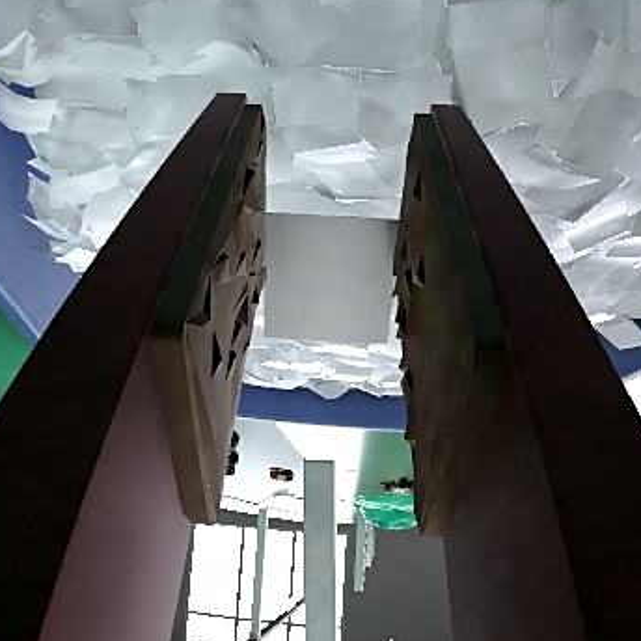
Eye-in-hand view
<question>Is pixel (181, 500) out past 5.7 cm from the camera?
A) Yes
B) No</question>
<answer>B</answer>
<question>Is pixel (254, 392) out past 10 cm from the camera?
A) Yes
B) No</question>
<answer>A</answer>
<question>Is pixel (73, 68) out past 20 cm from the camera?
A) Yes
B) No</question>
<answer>B</answer>
